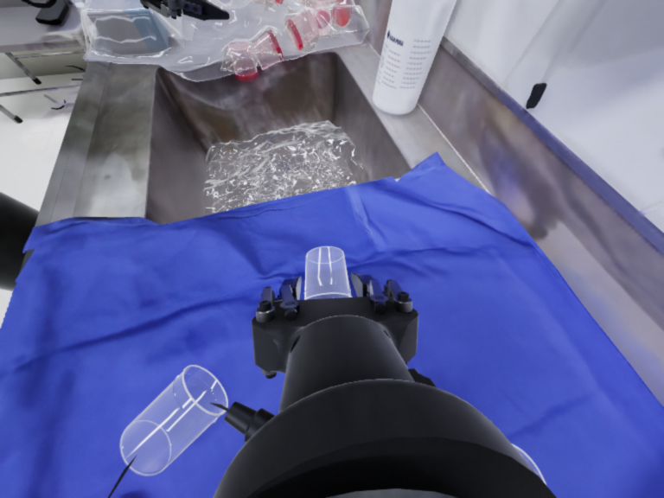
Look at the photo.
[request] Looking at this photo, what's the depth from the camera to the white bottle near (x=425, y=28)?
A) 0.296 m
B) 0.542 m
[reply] A
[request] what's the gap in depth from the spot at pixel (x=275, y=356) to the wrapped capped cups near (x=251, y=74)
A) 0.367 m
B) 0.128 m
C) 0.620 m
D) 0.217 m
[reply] A
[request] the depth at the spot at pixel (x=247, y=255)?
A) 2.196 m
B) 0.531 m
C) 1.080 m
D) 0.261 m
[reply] D
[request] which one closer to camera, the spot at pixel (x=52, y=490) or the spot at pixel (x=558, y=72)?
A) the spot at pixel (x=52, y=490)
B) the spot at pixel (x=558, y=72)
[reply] A
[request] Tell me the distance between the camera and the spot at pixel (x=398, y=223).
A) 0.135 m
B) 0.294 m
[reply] B
